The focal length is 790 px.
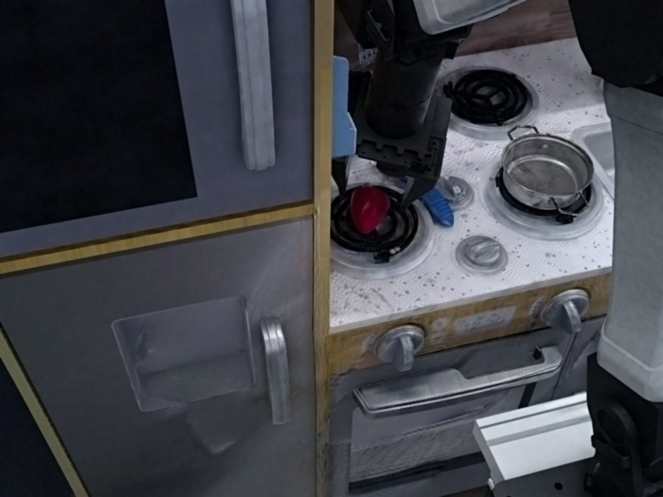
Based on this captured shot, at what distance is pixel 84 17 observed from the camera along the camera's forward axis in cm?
46.9

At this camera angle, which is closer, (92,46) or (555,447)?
(92,46)

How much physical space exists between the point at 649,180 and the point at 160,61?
30.3 cm

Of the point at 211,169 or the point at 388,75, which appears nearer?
the point at 211,169

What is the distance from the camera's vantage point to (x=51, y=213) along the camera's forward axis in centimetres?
57.6

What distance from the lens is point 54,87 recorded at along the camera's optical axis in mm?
499

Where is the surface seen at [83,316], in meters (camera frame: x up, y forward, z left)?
(-0.057, 0.670, 0.210)

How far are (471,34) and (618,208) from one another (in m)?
0.640

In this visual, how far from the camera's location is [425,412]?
1008 mm

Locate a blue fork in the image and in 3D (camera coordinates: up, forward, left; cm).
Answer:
(444, 216), at (3.5, 85.7, -12.2)

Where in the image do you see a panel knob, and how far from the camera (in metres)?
[562,310], 0.852 metres

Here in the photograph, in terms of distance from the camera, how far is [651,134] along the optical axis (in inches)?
16.01

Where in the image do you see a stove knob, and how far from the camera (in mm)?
(477, 248), 817 mm

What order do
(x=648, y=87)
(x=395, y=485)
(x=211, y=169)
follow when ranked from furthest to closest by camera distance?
(x=395, y=485) → (x=211, y=169) → (x=648, y=87)

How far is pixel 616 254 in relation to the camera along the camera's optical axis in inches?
18.65

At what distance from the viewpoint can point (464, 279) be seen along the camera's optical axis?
2.673 feet

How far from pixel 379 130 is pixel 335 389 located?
304 mm

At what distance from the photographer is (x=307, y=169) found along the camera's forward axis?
0.613 metres

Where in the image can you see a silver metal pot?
(556, 174)

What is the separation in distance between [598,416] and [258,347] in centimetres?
35.4

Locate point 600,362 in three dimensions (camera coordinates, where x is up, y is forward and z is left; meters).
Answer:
(-0.074, 0.511, -0.173)
